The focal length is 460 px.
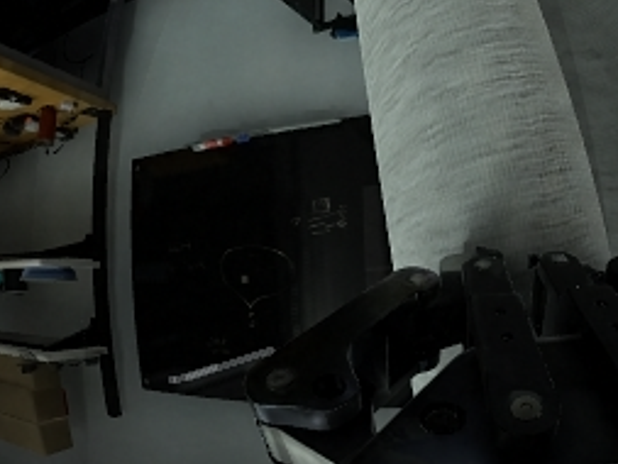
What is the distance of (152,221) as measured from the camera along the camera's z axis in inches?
67.41

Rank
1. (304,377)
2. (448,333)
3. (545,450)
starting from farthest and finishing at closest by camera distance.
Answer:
(448,333) → (304,377) → (545,450)

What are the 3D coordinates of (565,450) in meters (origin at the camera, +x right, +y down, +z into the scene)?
(0.039, 0.036, 0.061)

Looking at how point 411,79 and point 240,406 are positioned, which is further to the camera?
point 240,406

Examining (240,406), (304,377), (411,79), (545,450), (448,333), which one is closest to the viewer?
(545,450)

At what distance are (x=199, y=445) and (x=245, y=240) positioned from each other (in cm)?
79.4

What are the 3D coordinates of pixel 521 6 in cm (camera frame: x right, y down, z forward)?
(7.0, -7.9, 13.4)

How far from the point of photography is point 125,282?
5.782 ft

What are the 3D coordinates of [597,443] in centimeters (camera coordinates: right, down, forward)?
(4.5, 3.6, 6.0)

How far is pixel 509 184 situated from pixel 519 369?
0.232 feet

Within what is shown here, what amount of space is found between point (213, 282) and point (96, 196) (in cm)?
62.8

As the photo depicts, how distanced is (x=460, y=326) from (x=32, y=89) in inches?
72.34

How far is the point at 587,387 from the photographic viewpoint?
7.2cm

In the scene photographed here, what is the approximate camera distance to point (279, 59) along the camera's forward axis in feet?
5.151

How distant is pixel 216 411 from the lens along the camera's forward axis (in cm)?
156.2

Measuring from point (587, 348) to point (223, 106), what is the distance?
1.682 metres

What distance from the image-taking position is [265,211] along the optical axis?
150.4 cm

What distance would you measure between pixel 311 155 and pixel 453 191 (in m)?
1.330

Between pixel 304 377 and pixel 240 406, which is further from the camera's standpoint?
pixel 240 406

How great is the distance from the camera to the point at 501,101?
0.424 ft

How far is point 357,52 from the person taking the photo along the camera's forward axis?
1451 millimetres

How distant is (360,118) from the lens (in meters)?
1.391

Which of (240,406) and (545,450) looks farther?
(240,406)
